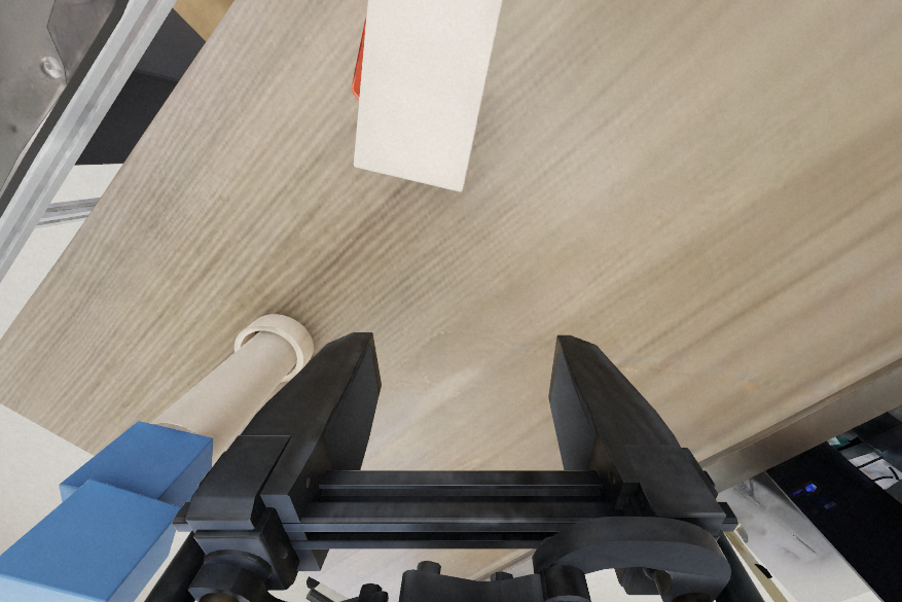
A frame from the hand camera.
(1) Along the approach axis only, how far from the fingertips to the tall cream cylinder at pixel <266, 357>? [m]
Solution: About 0.07 meters.
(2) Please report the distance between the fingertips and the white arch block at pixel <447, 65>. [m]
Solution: About 0.08 meters.
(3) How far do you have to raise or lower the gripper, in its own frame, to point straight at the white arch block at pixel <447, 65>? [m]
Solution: 0.08 meters up.
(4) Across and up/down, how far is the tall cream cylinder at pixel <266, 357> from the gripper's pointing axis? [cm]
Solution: 11 centimeters to the left and 5 centimeters down.
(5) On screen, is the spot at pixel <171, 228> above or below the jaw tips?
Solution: Above.
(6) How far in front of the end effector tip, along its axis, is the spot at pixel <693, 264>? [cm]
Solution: About 11 centimeters.
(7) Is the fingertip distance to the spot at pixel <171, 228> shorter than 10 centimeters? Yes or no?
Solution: No.
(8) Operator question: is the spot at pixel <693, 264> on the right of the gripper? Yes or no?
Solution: Yes.
